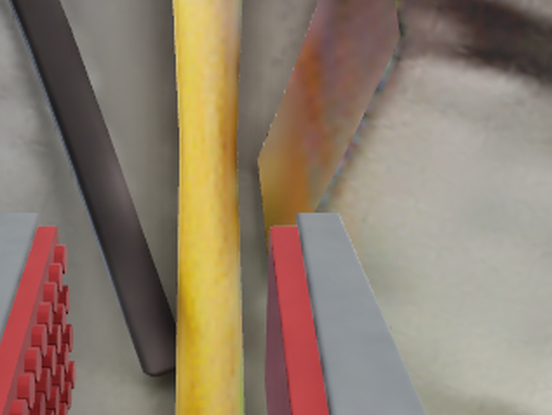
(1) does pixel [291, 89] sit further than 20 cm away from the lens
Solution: no
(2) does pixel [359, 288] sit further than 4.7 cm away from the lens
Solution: yes
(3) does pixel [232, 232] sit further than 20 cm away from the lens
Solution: no
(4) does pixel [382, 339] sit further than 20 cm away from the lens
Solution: no
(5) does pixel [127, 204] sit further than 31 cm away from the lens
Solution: no
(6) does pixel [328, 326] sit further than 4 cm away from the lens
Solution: yes
